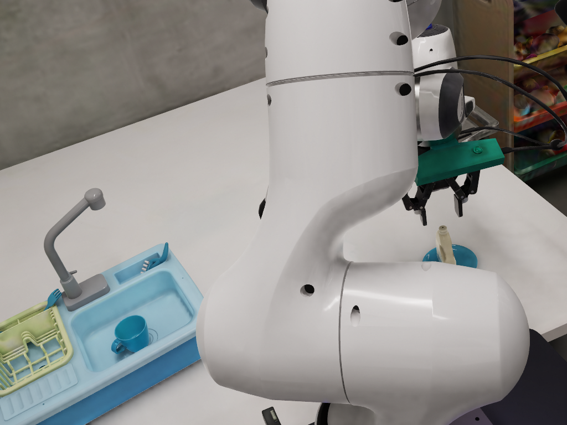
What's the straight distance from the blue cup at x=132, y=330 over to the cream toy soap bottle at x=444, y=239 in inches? 23.1
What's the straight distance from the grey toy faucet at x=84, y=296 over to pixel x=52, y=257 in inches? 4.0
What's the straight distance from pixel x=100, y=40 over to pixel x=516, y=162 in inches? 56.2
